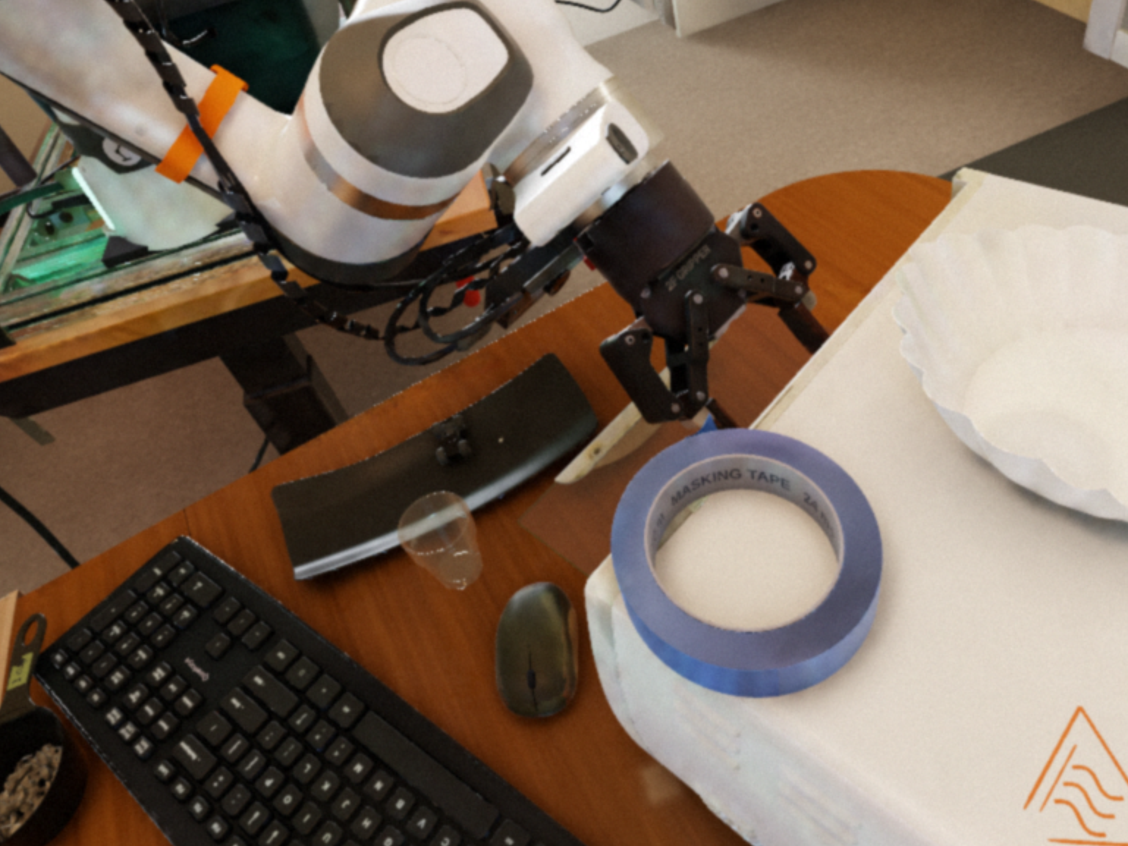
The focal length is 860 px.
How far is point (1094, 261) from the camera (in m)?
0.404
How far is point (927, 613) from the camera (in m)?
0.330
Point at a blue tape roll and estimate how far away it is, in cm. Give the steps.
Location: (742, 660)
Opposite edges: (613, 524), (878, 599)
Size in the image = √((878 − 613)² + (599 − 524)²) = 275 px
True size ≈ 10.7 cm
Depth = focal length × true size / size in the image = 860 × 10.7 / 275 = 33.5 cm
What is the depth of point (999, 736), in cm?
29.5
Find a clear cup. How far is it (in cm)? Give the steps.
Location: (446, 525)
Opposite edges: (421, 498), (464, 586)
Size in the image = √((464 − 421)² + (586 − 498)²) = 98 px
True size ≈ 7.2 cm
Depth = focal length × true size / size in the image = 860 × 7.2 / 98 = 63.2 cm
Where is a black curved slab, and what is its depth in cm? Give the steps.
Location: (496, 433)
Opposite edges: (286, 542), (586, 395)
Size in the image = √((586 − 286)² + (542 − 395)²) = 334 px
True size ≈ 26.1 cm
Depth = focal length × true size / size in the image = 860 × 26.1 / 334 = 67.2 cm
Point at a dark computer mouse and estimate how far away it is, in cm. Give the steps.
Location: (530, 638)
Opposite edges: (536, 583), (536, 718)
Size in the image = 718 − 583 = 135 px
True size ≈ 8.8 cm
Depth = focal length × true size / size in the image = 860 × 8.8 / 135 = 56.1 cm
